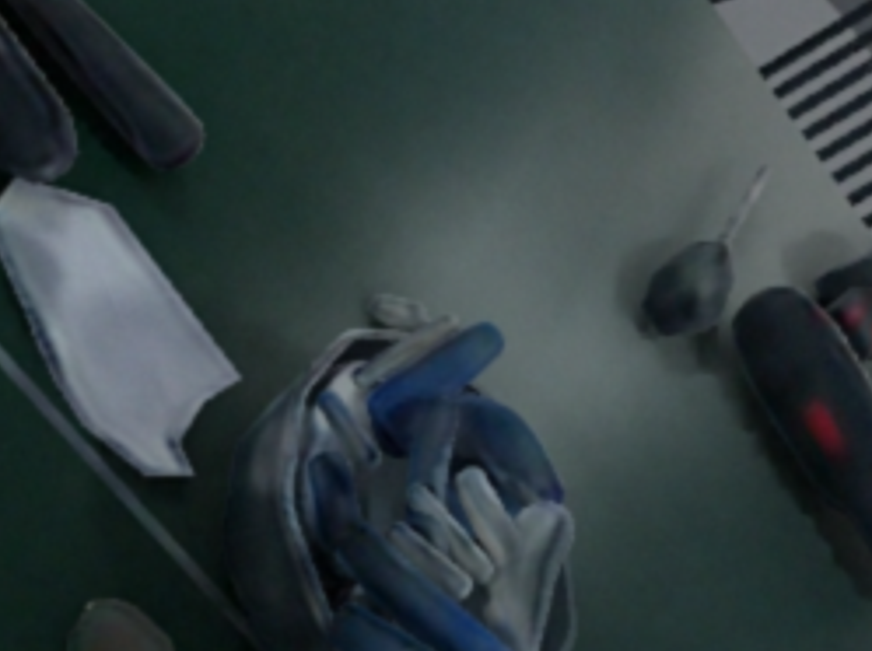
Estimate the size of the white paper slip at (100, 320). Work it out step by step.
Real size ≈ 10.3 cm
Edge pixels: (3, 192), (185, 432)
Apparent size = √((185 - 3)² + (432 - 192)²) = 301 px
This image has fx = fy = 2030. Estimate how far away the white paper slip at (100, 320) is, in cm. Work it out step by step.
Depth = focal length × real size / apparent size = 2030 × 10.3 / 301 = 69.5 cm
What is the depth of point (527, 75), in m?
0.99
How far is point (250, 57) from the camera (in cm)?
81.6
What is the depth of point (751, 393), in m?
1.04
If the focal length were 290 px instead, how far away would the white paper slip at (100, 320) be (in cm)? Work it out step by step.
Depth = focal length × real size / apparent size = 290 × 10.3 / 301 = 9.9 cm
